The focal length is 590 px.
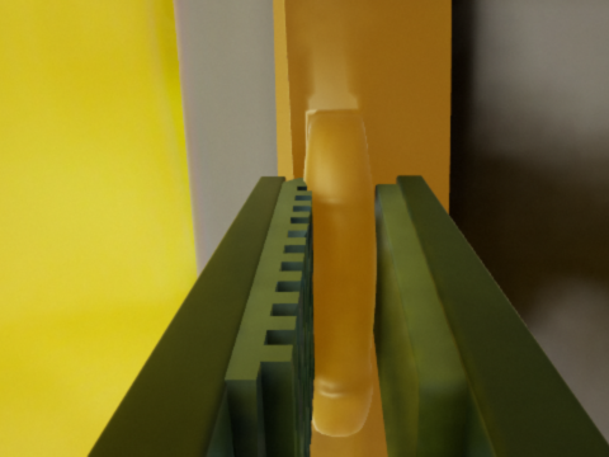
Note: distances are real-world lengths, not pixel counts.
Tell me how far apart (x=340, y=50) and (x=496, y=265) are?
5.3cm

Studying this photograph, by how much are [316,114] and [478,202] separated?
1.84 inches

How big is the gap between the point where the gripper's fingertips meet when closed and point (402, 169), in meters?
0.02

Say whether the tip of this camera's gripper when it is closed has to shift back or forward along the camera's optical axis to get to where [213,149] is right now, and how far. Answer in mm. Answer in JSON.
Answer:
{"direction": "forward", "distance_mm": 124}

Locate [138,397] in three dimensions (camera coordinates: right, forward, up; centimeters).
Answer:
(-1.0, 3.5, -1.0)

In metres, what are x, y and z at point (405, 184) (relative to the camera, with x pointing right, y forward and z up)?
(0.013, 0.075, 0.006)

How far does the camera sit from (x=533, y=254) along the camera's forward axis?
0.10 meters

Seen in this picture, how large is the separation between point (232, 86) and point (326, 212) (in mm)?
129

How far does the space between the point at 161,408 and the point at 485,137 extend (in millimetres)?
91

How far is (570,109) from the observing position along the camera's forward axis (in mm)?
95

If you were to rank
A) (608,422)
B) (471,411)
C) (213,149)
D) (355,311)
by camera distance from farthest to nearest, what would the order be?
1. (213,149)
2. (608,422)
3. (355,311)
4. (471,411)

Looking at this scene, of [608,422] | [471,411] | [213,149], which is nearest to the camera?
[471,411]

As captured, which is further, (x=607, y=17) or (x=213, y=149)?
(x=213, y=149)

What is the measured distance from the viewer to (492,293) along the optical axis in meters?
0.05

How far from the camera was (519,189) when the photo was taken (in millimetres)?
105

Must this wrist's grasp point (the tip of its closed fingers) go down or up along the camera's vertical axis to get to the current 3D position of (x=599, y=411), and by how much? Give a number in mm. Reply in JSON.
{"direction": "down", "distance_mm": 27}

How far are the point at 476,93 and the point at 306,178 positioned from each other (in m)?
0.05

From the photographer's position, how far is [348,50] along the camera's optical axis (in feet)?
0.28

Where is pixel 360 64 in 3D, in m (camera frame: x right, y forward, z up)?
(0.008, 0.084, 0.024)

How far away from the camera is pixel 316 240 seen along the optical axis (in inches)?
2.95

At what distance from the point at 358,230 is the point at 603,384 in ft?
0.18

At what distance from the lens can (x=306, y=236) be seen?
0.06m

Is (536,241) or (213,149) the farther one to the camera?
(213,149)

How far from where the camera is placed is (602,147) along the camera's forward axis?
0.09m

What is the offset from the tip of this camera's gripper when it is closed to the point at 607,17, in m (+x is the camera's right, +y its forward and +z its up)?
(0.042, 0.005, 0.037)

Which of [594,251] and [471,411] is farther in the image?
[594,251]

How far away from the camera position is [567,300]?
9.9 cm
